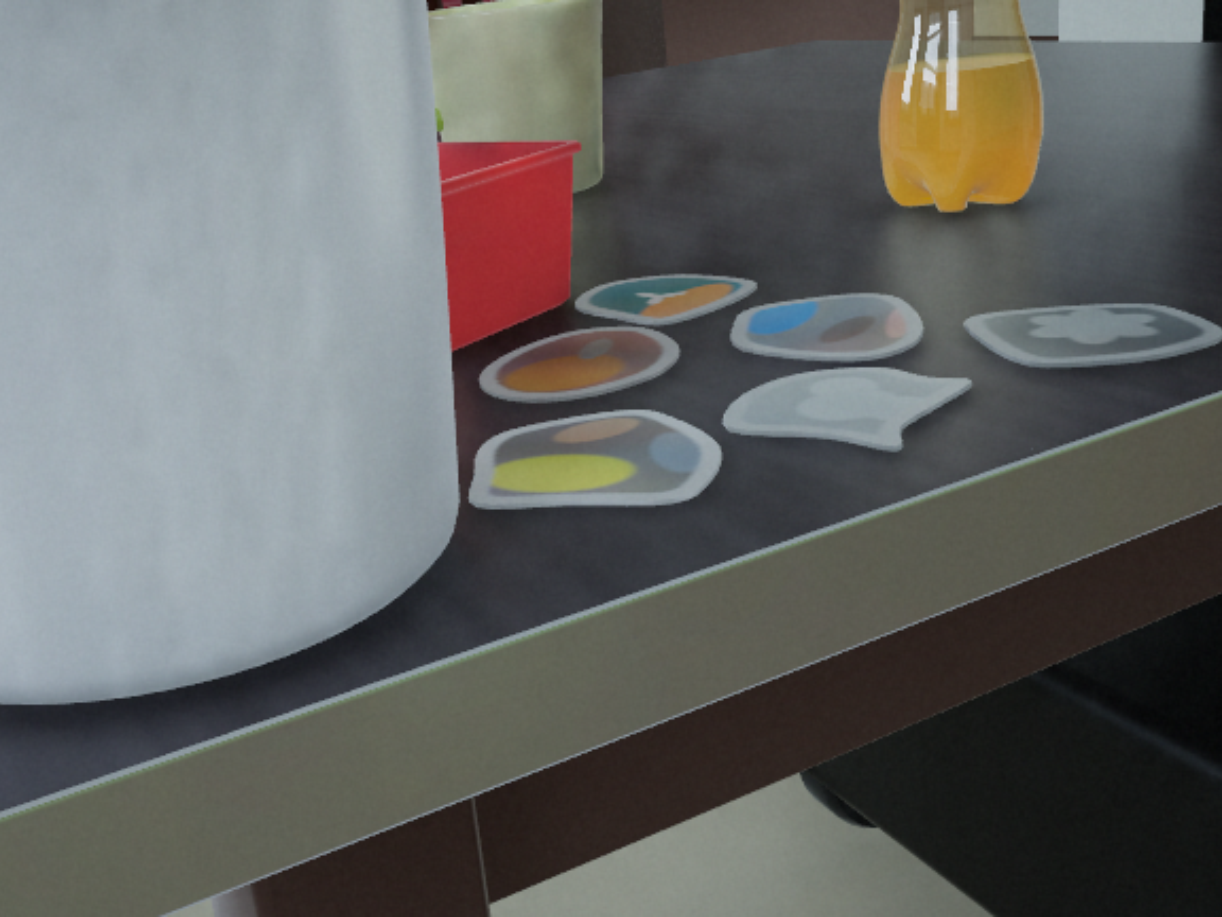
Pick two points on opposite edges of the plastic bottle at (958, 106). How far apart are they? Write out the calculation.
Physical size ≈ 6.3 cm
Edges: (880, 106), (1043, 106)
Size in the image = 1043 - 880 = 163 px
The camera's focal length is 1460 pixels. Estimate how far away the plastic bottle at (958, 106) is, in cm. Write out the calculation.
Distance from the camera = focal length · physical size / size in the image = 1460 · 6.3 / 163 = 56.4 cm
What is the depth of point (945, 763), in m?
1.080
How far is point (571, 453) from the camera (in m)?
0.374
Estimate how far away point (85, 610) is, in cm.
26.3
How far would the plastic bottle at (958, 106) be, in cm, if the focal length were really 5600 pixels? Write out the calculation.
Distance from the camera = focal length · physical size / size in the image = 5600 · 6.3 / 163 = 216.4 cm
